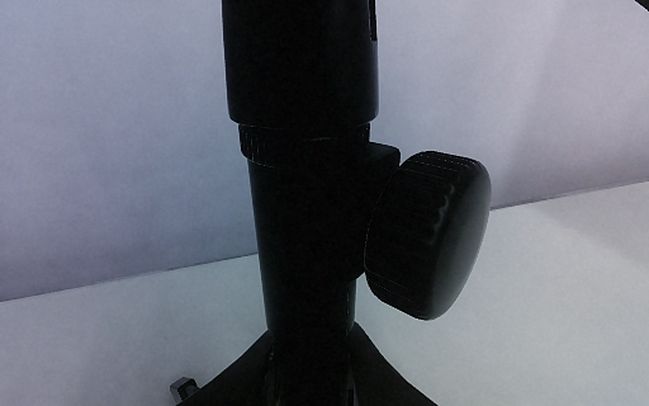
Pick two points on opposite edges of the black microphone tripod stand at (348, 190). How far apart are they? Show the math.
True span ≈ 3.3 cm
Opposite edges: (252, 208), (484, 166)
Apparent span = √((484 - 252)² + (208 - 166)²) = 236 px
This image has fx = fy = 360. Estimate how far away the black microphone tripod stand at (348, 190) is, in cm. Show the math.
Depth = focal length · true span / apparent span = 360 · 3.3 / 236 = 5.0 cm
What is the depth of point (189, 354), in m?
0.22
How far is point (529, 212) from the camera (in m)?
0.37
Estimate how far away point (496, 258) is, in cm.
30.3
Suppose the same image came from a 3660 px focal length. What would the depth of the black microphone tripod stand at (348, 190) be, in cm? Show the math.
Depth = focal length · true span / apparent span = 3660 · 3.3 / 236 = 51.2 cm
